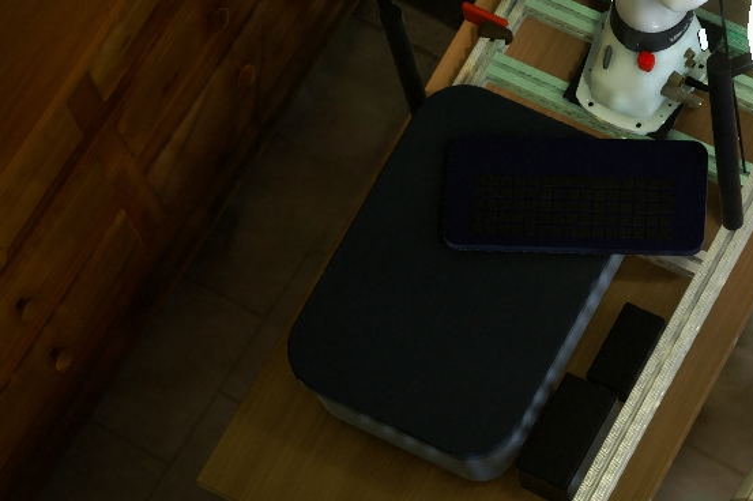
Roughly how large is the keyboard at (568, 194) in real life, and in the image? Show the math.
True span: about 37.0 cm
Edge pixels: (445, 191), (706, 198)
Span in pixels = sqrt((706 - 445)^2 + (198 - 191)^2) = 261 px
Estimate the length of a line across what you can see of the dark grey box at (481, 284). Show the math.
True span: about 36.5 cm
Edge pixels: (355, 217), (580, 338)
Span in pixels = sqrt((580 - 355)^2 + (338 - 217)^2) = 255 px
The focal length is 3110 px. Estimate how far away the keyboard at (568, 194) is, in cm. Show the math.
Distance from the camera = focal length * true span / span in pixels = 3110 * 37.0 / 261 = 440.9 cm
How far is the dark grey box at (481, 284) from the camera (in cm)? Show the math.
Distance from the camera = focal length * true span / span in pixels = 3110 * 36.5 / 255 = 445.2 cm
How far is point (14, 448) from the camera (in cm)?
515.8
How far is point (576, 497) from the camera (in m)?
4.41
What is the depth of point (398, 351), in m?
4.36
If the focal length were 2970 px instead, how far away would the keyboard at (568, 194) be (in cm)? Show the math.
Distance from the camera = focal length * true span / span in pixels = 2970 * 37.0 / 261 = 421.0 cm
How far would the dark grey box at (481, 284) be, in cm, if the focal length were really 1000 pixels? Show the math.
Distance from the camera = focal length * true span / span in pixels = 1000 * 36.5 / 255 = 143.1 cm
